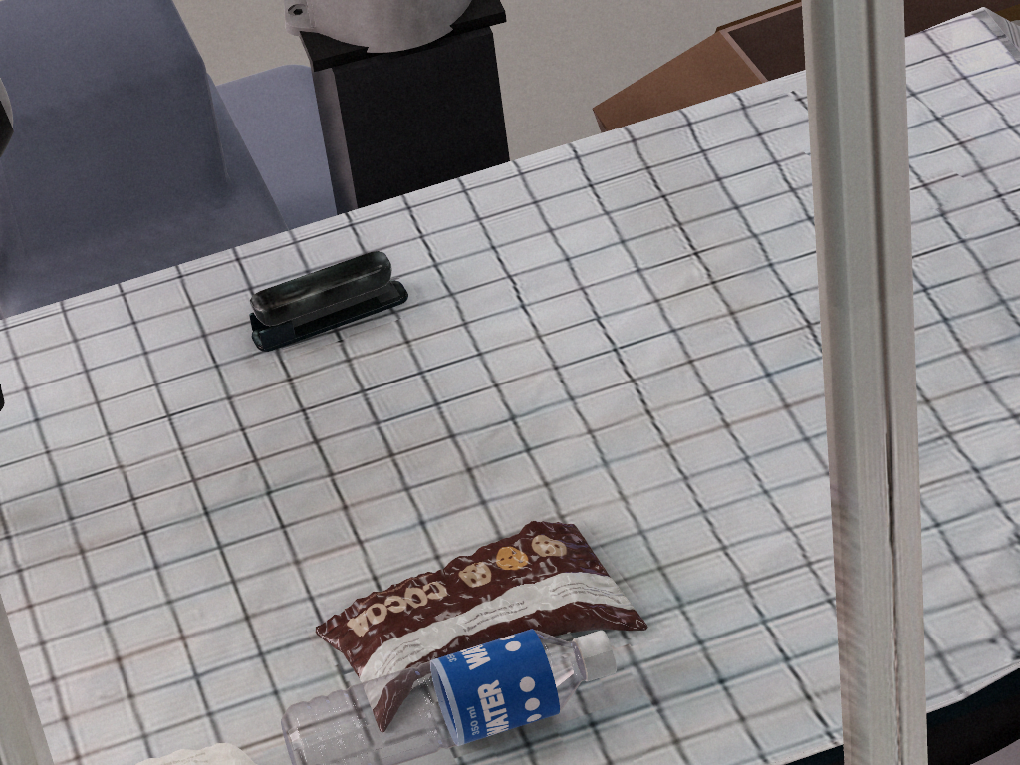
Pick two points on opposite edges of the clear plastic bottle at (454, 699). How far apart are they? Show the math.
Actual size: about 20.7 cm
Edges: (288, 753), (582, 659)
Size in pixels = sqrt((582 - 288)^2 + (753 - 659)^2) = 309 px
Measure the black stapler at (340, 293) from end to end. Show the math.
Actual size: about 11.5 cm
Edges: (251, 326), (391, 276)
Size in pixels = sqrt((391 - 251)^2 + (326 - 276)^2) = 149 px
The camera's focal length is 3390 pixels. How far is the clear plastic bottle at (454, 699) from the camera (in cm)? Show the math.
Distance from the camera = focal length * actual size / size in pixels = 3390 * 20.7 / 309 = 227.1 cm
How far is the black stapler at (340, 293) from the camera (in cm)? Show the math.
Distance from the camera = focal length * actual size / size in pixels = 3390 * 11.5 / 149 = 261.6 cm
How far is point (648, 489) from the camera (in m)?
2.447
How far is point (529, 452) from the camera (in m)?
2.488
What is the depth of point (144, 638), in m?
2.390
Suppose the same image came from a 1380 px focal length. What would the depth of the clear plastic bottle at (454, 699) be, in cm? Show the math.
Distance from the camera = focal length * actual size / size in pixels = 1380 * 20.7 / 309 = 92.4 cm
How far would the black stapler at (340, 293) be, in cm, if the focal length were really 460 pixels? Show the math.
Distance from the camera = focal length * actual size / size in pixels = 460 * 11.5 / 149 = 35.5 cm
